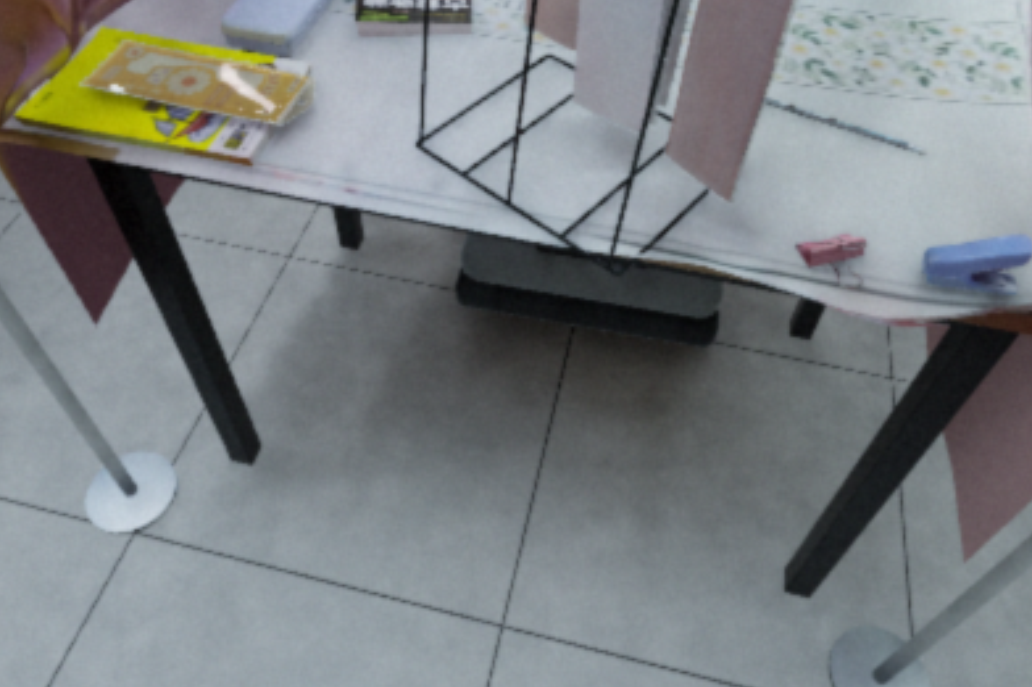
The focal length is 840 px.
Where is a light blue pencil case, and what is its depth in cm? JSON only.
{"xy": [288, 1], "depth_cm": 96.6}
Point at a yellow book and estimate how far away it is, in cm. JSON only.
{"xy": [53, 111], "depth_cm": 85.0}
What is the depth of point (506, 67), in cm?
94.5
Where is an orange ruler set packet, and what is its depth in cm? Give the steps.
Location: (177, 80)
Edge pixels: (97, 63), (312, 102)
Size in the image = √((312 - 97)² + (102 - 63)²) = 219 px
True size ≈ 24.0 cm
Distance = focal length · true size / size in the image = 840 · 24.0 / 219 = 92.1 cm
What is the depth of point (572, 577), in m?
1.299
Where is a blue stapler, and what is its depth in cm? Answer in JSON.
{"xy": [978, 272], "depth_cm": 72.4}
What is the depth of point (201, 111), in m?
0.858
